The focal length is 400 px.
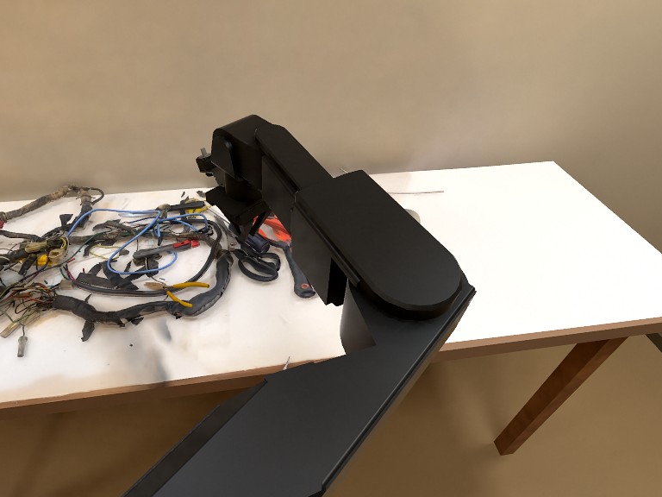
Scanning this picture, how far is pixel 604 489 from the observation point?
1290 millimetres

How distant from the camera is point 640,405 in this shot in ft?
4.947

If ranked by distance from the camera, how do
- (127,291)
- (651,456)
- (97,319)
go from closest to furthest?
(97,319) → (127,291) → (651,456)

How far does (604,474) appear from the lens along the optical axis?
1.324 m

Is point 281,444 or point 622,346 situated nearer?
point 281,444

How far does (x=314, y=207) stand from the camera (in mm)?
357

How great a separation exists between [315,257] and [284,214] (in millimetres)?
98

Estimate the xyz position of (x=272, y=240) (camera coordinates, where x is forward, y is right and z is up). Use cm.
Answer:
(79.7, -12.1, 1.7)

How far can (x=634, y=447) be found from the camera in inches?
54.93

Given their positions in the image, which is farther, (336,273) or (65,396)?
(65,396)

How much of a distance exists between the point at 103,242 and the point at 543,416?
48.04 inches

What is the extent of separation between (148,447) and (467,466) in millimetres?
1037

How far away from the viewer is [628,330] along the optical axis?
734 millimetres

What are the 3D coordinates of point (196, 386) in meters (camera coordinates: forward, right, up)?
(0.591, -0.208, -0.210)

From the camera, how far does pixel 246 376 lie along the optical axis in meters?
0.601

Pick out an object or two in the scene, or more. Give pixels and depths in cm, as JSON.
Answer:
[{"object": "grey cutter", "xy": [141, 254], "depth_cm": 75.7}, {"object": "wiring harness branch", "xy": [4, 217], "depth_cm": 80.5}, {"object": "black handled scissors", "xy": [234, 243], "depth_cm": 80.2}]

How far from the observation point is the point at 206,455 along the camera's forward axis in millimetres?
233

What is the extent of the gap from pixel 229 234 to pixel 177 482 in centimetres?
63.8
